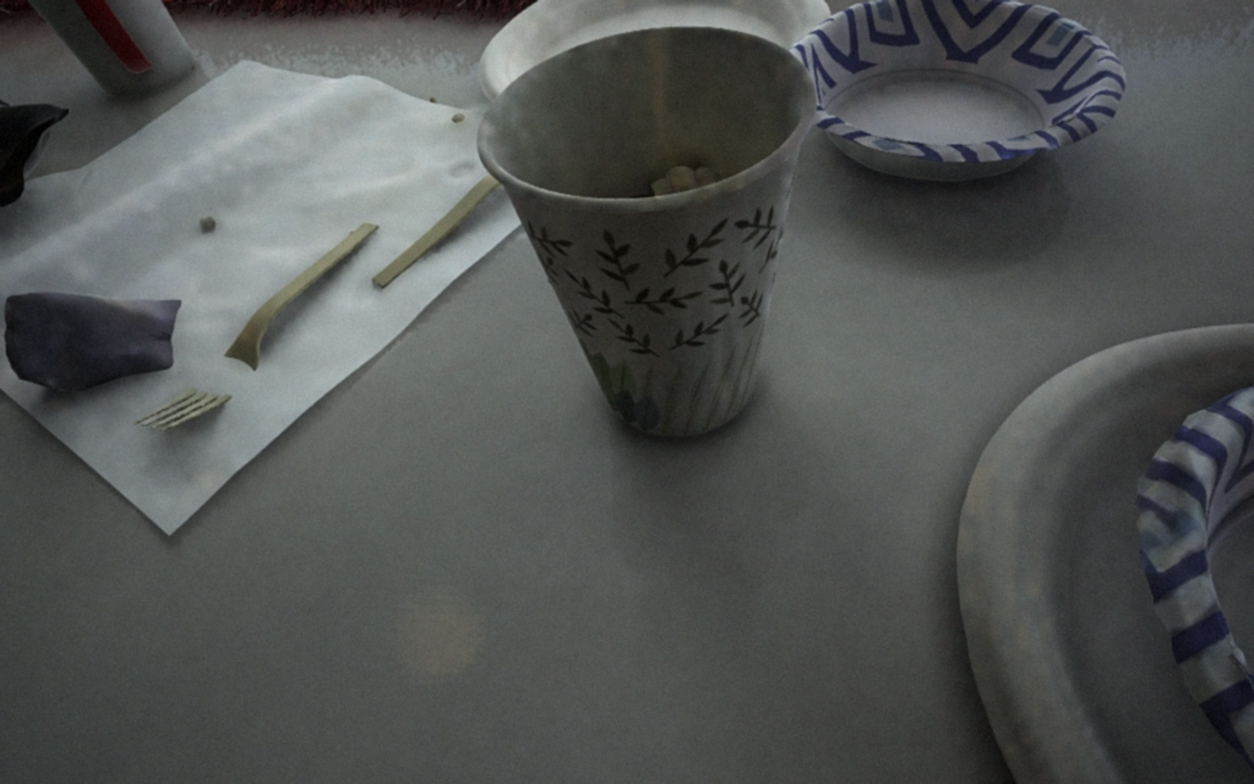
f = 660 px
Question: Jaw opening for the patterned paper cup at 638,92, in centimeters? Use a full sentence.
Answer: A gripper closing on the patterned paper cup at 638,92 needs an opening of about 8 cm.

Question: How far apart, point to point, are the fork at 247,344 and the patterned paper cup at 638,92, in centimeters? Use a full sentence.
Answer: distance from the fork at 247,344 to the patterned paper cup at 638,92 is roughly 21 cm

Question: How big is the patterned paper cup at 638,92 along its longest side, in centimeters? Use a full sentence.
Answer: Taking its longest dimension, the patterned paper cup at 638,92 measures about 11 cm.

Question: Checking: how far is the fork at 247,344 from my camera right now, in centimeters? Use a full sentence.
Answer: From the viewpoint of this photo, the fork at 247,344 is 30 cm away.

